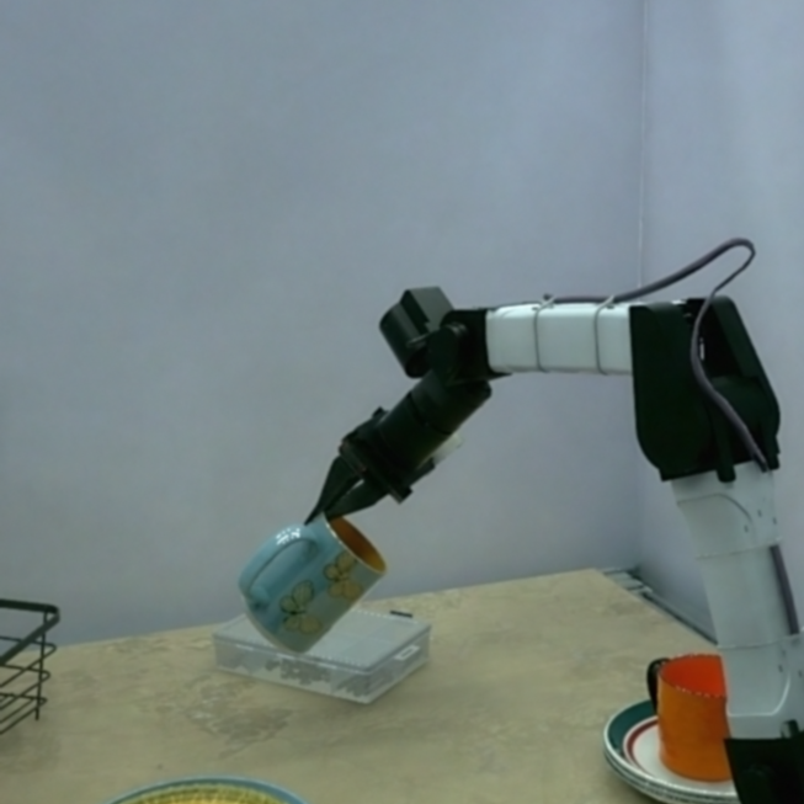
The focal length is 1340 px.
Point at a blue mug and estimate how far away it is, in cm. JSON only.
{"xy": [320, 580], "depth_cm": 120.9}
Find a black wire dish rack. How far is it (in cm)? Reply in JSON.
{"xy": [40, 633], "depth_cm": 125.3}
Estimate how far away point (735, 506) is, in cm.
95.4
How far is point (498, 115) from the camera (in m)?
1.610
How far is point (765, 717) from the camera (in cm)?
94.7
